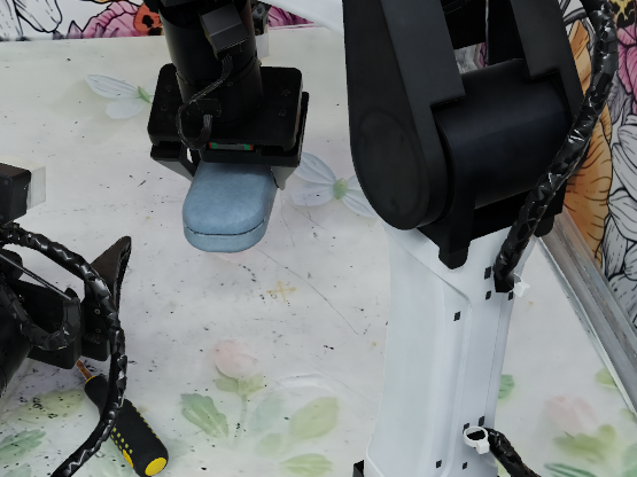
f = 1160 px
the black screwdriver at [142, 437] / the spot at [231, 189] distance	189 mm
the spot at [276, 204] / the spot at [382, 459] distance	473 mm
the spot at [520, 78] / the spot at [399, 124] distance	66 mm
the spot at [161, 114] / the spot at [425, 344] distance	324 mm
the black screwdriver at [142, 437] to the spot at [399, 124] depth separation	343 mm
closer one (the spot at [231, 189], the spot at [382, 459])	The spot at [382, 459]
viewer distance to the spot at [161, 114]	817 mm
